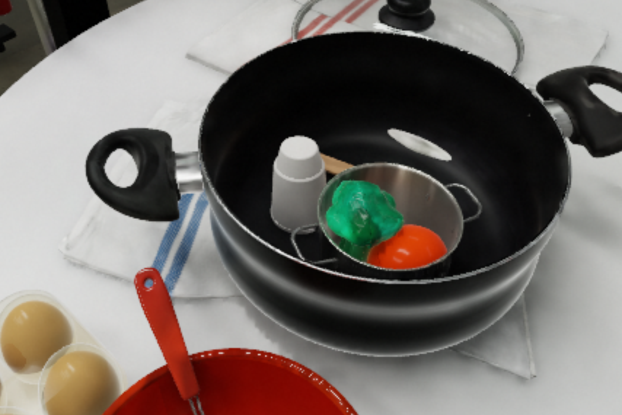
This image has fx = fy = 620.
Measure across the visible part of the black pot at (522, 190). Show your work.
True size: about 30.5 cm
Opposite edges: (93, 146), (557, 223)
Size in pixels = sqrt((557 - 93)^2 + (223 - 146)^2) = 470 px
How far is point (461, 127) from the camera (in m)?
0.518
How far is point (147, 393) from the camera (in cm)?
34.1
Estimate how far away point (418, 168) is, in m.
0.528
